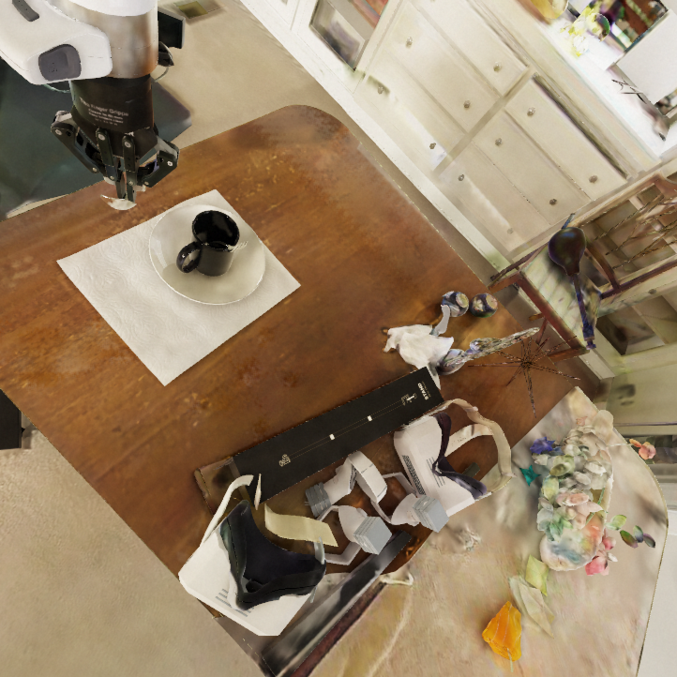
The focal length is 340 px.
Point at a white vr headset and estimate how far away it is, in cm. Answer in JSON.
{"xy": [428, 462], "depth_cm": 62.8}
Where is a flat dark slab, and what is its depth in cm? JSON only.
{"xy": [298, 648], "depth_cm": 53.4}
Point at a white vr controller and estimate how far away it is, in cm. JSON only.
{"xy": [373, 540], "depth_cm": 51.1}
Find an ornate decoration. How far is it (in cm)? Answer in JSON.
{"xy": [445, 363], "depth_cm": 78.4}
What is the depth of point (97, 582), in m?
1.094
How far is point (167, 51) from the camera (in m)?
0.322
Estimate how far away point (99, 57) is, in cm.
27.3
